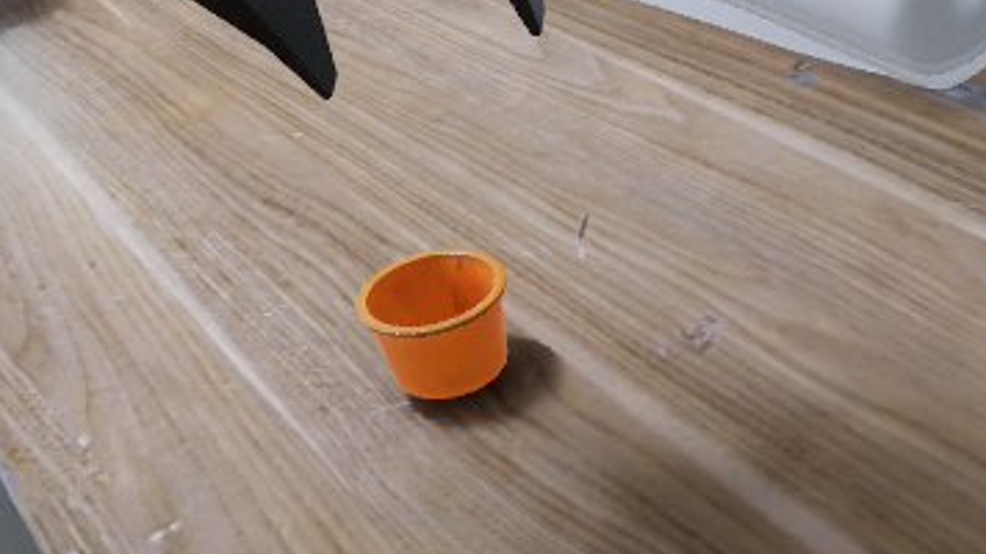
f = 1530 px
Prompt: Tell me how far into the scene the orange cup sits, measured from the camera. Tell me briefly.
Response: 65.2 cm from the camera.

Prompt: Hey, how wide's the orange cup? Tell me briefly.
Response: 5.6 cm, roughly.

